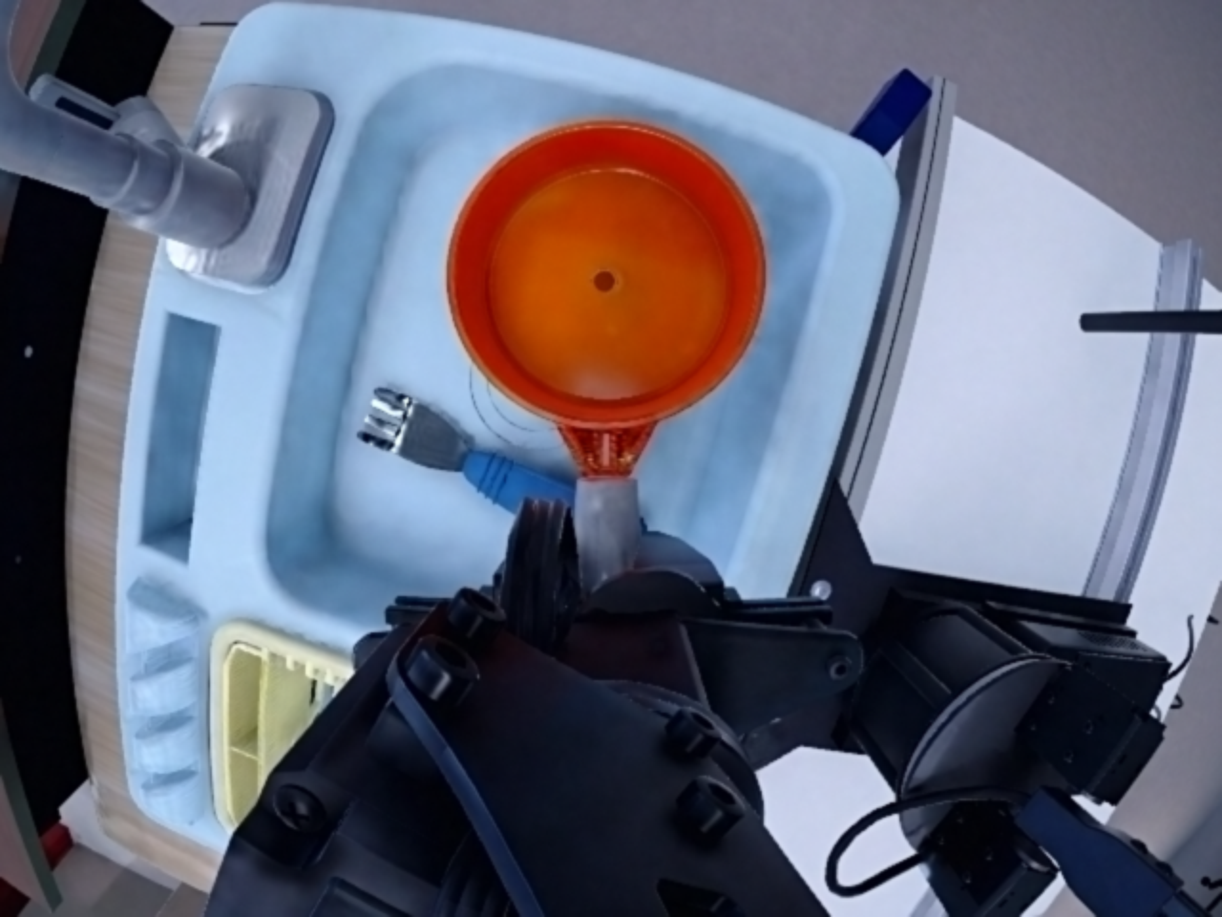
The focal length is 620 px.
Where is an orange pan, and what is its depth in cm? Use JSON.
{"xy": [631, 293], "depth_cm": 19.4}
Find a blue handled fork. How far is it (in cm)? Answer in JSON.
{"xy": [512, 480], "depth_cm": 25.1}
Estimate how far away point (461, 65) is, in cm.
18.6
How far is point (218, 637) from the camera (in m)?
0.204
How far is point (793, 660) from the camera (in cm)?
11.5
